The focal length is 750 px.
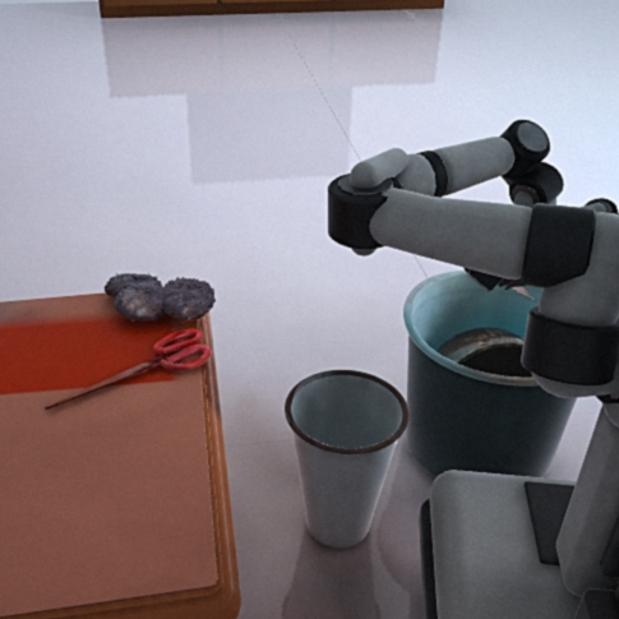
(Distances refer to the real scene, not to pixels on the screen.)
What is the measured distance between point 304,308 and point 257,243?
36.2cm

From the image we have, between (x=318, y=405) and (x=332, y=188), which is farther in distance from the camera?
(x=318, y=405)

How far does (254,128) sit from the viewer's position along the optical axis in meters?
2.959

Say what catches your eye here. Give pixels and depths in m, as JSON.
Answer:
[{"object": "red scissors", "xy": [96, 387], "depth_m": 0.952}, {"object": "pale blue-grey container", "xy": [368, 412], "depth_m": 1.295}]

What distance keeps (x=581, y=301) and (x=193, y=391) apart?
0.479 metres

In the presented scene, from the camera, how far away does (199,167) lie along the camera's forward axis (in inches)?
103.63

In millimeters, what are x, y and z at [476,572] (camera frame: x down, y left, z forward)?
(361, -229, 1042)

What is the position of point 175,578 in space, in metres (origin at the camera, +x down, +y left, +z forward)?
(0.264, 0.132, 0.730)

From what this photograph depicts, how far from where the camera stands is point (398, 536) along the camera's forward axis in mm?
1337

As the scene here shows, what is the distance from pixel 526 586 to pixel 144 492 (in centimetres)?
54.5

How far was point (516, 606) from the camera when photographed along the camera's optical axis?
100.0 centimetres

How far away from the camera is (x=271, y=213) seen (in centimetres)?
235.4

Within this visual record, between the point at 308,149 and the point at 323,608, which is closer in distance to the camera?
the point at 323,608

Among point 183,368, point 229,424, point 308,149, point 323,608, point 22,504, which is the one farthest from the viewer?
point 308,149

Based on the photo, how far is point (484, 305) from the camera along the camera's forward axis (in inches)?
60.20

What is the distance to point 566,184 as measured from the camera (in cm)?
258.7

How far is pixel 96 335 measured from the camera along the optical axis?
1056 mm

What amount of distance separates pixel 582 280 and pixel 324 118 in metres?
2.432
